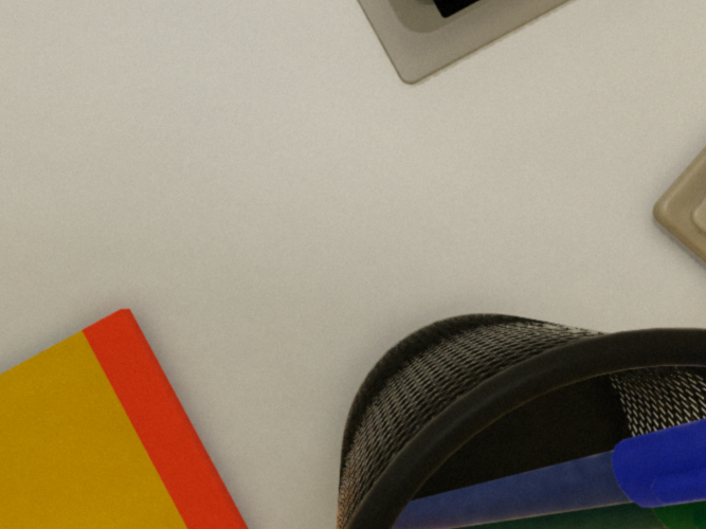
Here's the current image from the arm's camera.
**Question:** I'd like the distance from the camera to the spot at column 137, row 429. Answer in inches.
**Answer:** 6.4 in

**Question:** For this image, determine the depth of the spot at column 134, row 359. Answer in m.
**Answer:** 0.163 m

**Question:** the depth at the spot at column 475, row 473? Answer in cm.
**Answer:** 15.3 cm

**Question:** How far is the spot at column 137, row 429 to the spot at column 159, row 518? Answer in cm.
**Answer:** 2.8 cm

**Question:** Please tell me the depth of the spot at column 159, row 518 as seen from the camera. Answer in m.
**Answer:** 0.161 m

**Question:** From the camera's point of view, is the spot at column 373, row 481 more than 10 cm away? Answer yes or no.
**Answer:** no

